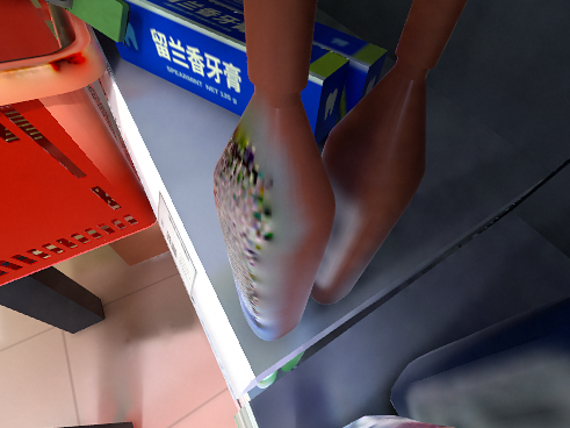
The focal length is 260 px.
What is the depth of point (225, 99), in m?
0.193
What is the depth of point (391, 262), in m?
0.146
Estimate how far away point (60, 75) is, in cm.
16.7
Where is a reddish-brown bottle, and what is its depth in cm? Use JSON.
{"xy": [282, 161], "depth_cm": 4.1}
